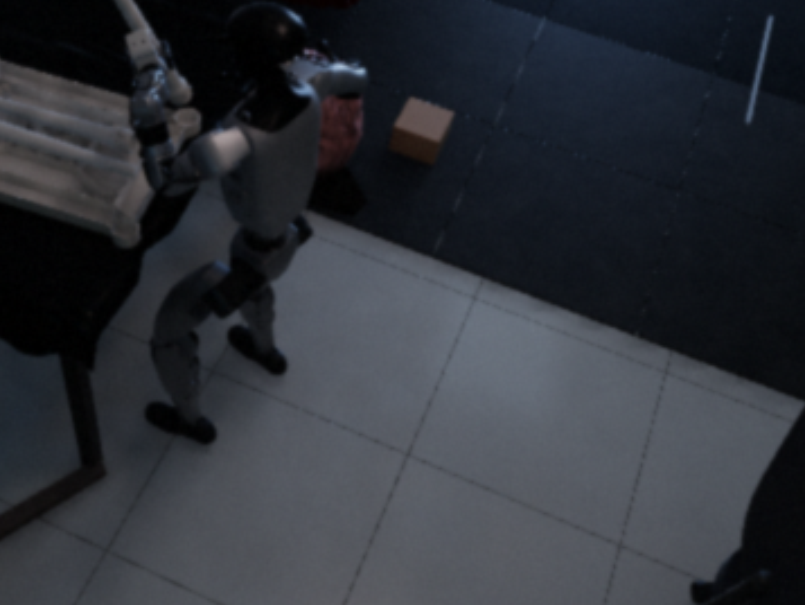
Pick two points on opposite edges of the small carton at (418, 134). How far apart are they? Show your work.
Real span ≈ 19.3 cm
Edge pixels: (411, 157), (430, 103)
Span in pixels = √((430 - 411)² + (157 - 103)²) = 57 px
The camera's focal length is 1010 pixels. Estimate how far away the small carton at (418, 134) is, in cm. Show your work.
Distance = focal length × real span / span in pixels = 1010 × 19.3 / 57 = 342.0 cm
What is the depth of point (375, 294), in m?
3.04
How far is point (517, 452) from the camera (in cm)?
275.7
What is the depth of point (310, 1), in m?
3.48
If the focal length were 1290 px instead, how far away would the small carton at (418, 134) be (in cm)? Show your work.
Distance = focal length × real span / span in pixels = 1290 × 19.3 / 57 = 436.8 cm
